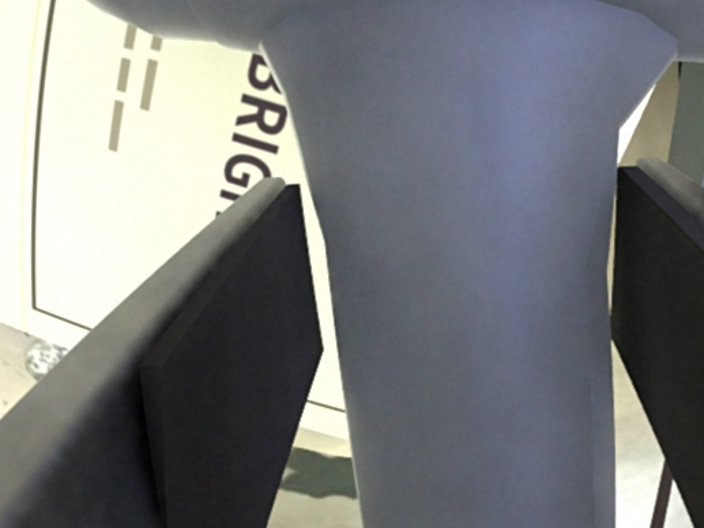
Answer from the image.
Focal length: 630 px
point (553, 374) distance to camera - 2.9 inches
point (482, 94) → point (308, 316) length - 1.6 inches
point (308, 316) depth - 3.7 inches
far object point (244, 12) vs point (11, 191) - point (11, 191)
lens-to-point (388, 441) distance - 3.1 inches
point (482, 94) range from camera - 2.8 inches
